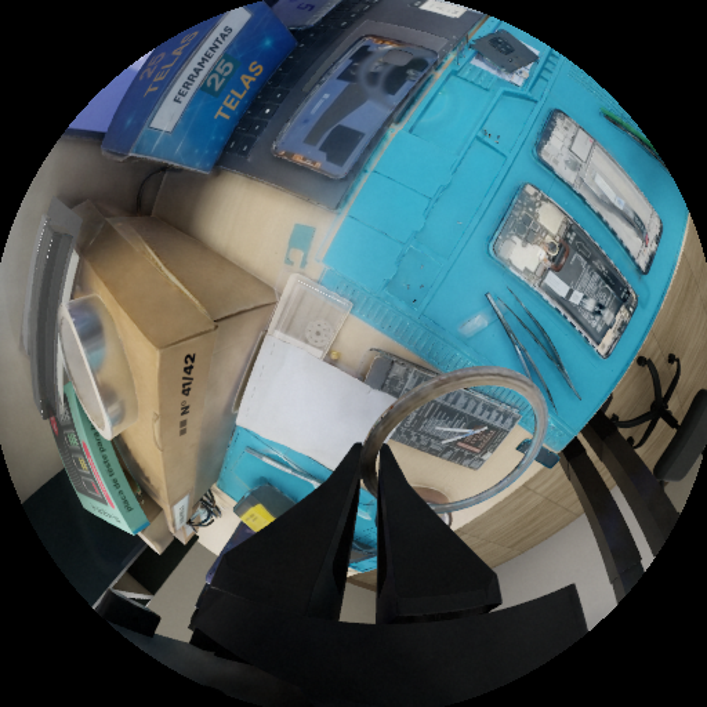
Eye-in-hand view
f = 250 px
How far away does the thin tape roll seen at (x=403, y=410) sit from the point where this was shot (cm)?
8.6 centimeters, roughly.

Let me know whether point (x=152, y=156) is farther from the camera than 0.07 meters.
Yes.

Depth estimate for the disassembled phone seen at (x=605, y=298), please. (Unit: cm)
Estimated at 13.2 centimeters.

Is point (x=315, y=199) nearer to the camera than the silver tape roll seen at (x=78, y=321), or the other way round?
The silver tape roll seen at (x=78, y=321) is closer.

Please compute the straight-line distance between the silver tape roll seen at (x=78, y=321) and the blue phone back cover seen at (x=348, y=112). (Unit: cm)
It's about 22.9 centimeters.

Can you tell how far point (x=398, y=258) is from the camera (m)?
I'd say 0.172 meters.

